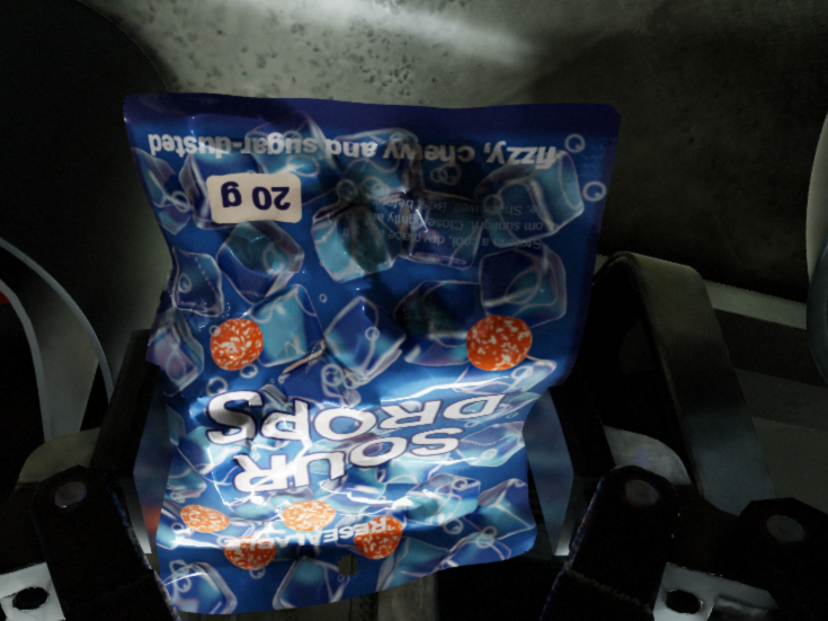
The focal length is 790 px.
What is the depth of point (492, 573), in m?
0.268
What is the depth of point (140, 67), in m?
0.340
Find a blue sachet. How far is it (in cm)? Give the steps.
Position in the image: (419, 293)
Opposite edges: (146, 353), (577, 353)
Size in the image = 577 - 146 = 431 px
Physical size ≈ 7.5 cm
Depth = focal length * physical size / size in the image = 790 * 7.5 / 431 = 13.7 cm
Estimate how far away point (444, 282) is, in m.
0.127
